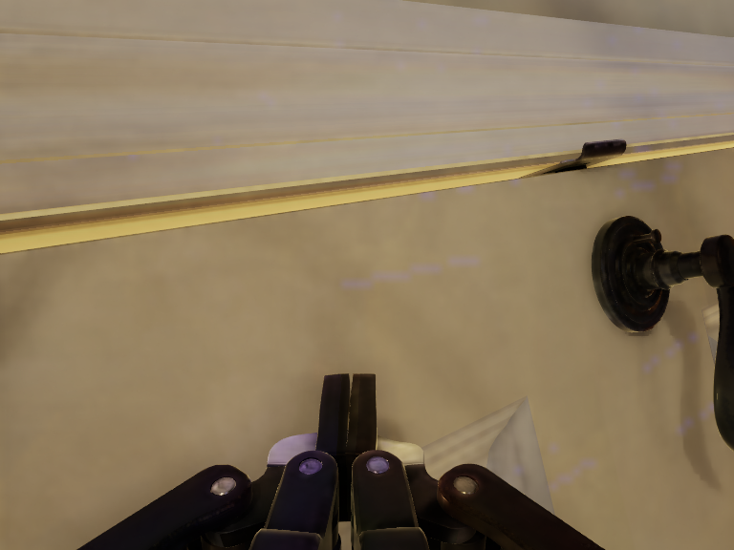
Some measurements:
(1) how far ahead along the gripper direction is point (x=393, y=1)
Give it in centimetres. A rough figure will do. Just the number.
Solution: 9
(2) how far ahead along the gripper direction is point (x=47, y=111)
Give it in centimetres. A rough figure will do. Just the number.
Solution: 1
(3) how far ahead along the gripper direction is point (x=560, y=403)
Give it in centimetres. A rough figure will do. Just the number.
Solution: 8
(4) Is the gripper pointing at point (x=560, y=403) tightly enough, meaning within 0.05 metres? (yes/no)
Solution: no
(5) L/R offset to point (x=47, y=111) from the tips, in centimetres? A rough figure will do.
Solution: 8 to the left
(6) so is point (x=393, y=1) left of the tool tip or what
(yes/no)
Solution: no
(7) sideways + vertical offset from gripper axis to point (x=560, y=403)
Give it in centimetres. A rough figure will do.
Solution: 10 to the right, 5 down
